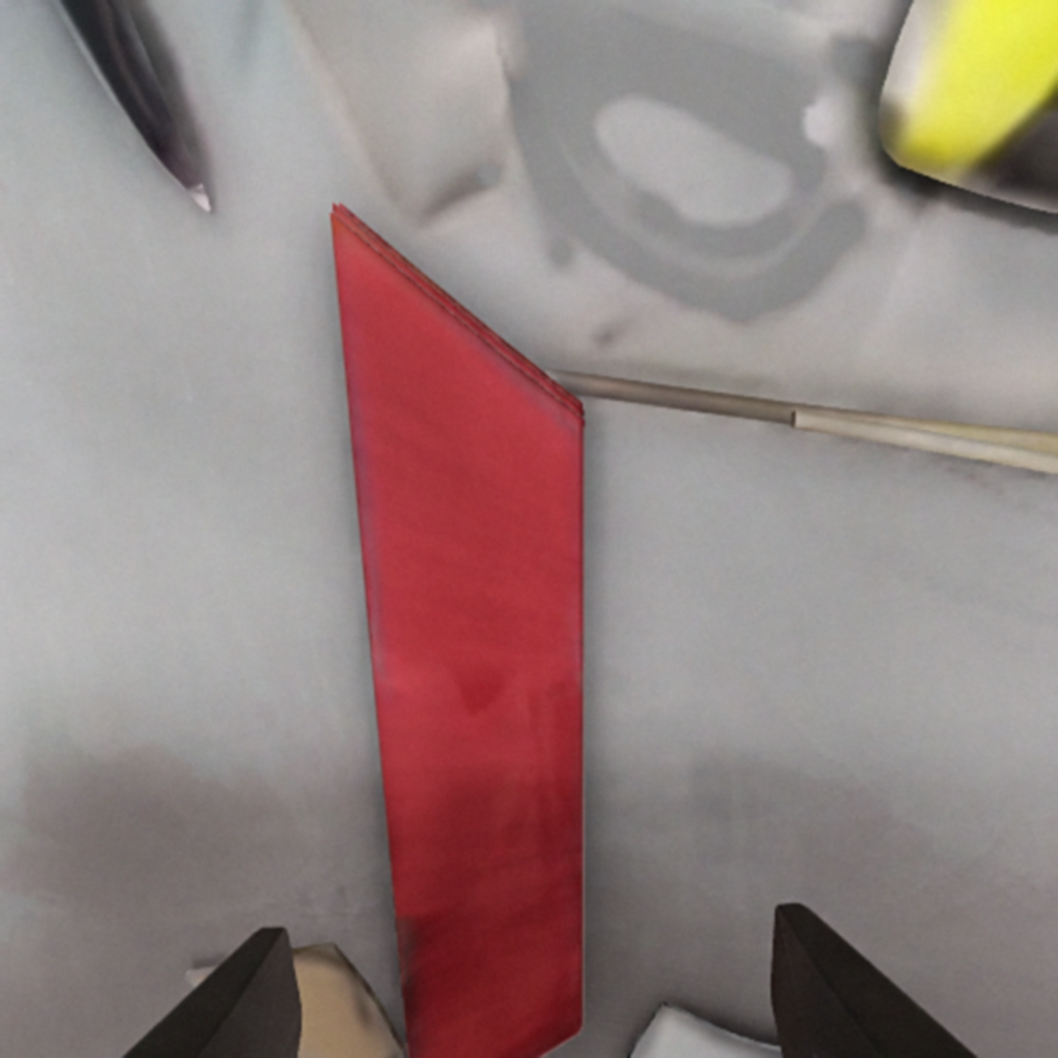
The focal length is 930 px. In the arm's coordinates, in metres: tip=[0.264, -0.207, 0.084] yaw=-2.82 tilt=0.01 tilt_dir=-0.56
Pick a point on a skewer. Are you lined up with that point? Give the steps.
Skewer: at (813, 422)
Spot straight below the gripper: (531, 723)
Gap right in the picture ≈ 0.043 m
Gap up in the picture ≈ 0.046 m
Picture right, in the arm's axes = (cos(yaw), sin(yaw)) = (cos(-2.82), sin(-2.82)) = (-0.949, -0.316)
Picture up, in the arm's axes = (-sin(yaw), cos(yaw)) = (0.316, -0.949)
Move = gap right * picture right + gap up * picture up = 0.043 * (-0.949, -0.316) + 0.046 * (0.316, -0.949) = (-0.026, -0.057) m
Target = tip + move = (0.264, -0.207) + (-0.026, -0.057) = (0.238, -0.264) m
Length of the move = sqrt((-0.026)^2 + (-0.057)^2) = 0.063 m
Lined up (within 0.02 m)? 0.063 >= 0.02, so no
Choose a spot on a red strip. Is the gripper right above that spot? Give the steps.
Red strip: at (445, 474)
Spot straight below the gripper: (531, 723)
Gap right in the picture ≈ -0.010 m
Gap up in the picture ≈ 0.041 m
Picture right, in the arm's axes = (cos(yaw), sin(yaw)) = (cos(-2.82), sin(-2.82)) = (-0.949, -0.316)
Picture up, in the arm's axes = (-sin(yaw), cos(yaw)) = (0.316, -0.949)
Move = gap right * picture right + gap up * picture up = -0.010 * (-0.949, -0.316) + 0.041 * (0.316, -0.949) = (0.022, -0.036) m
Target = tip + move = (0.264, -0.207) + (0.022, -0.036) = (0.286, -0.243) m
Length of the move = sqrt(0.022^2 + (-0.036)^2) = 0.042 m
Lined up (within 0.02 m)? 0.042 >= 0.02, so no
